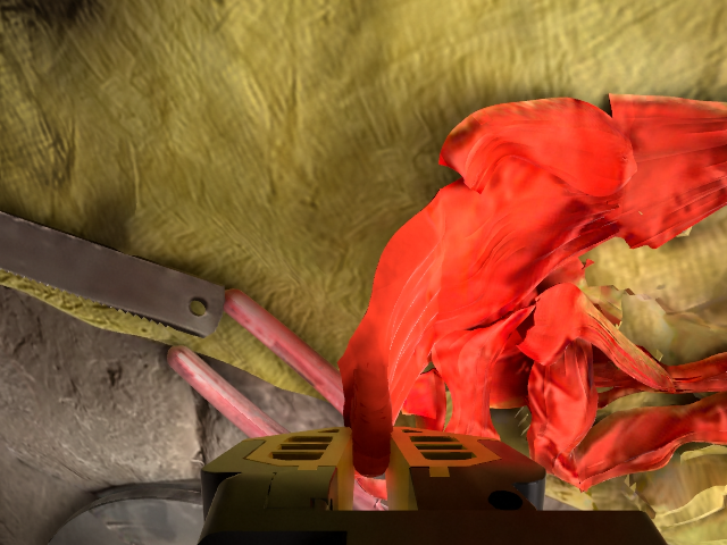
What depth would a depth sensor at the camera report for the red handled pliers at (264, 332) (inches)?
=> 11.7
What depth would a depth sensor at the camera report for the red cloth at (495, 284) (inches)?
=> 8.9
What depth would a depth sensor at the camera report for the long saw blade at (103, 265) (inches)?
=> 11.8
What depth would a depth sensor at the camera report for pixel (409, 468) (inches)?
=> 5.0
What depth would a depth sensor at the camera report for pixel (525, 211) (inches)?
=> 8.6
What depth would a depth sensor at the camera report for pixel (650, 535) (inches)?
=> 3.9
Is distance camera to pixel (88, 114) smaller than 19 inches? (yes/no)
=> yes
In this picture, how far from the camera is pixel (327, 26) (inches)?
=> 9.1
